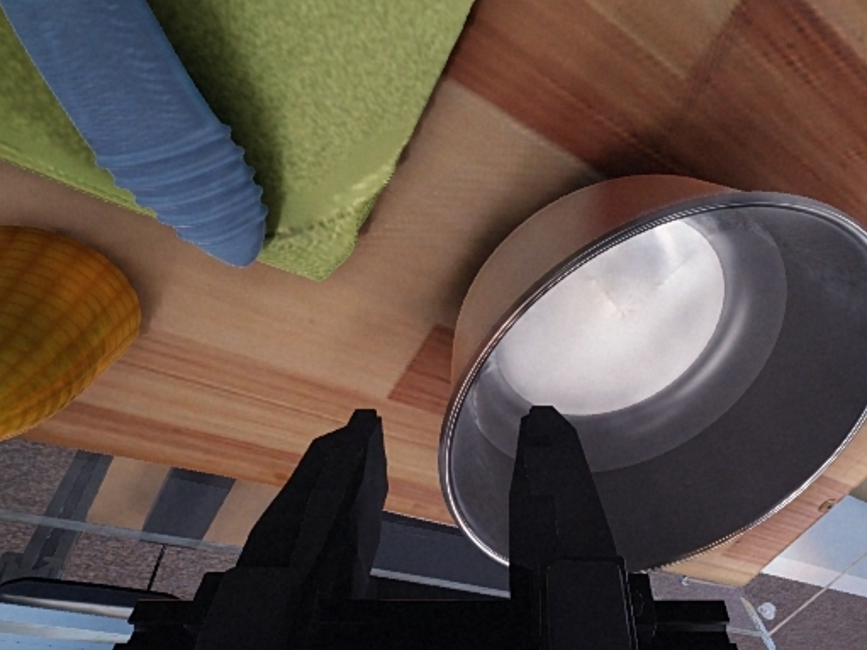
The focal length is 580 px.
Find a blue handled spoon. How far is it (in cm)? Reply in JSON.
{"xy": [160, 158], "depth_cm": 9.9}
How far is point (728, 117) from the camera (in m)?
0.151
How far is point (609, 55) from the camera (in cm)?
13.5
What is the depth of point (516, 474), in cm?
10.9
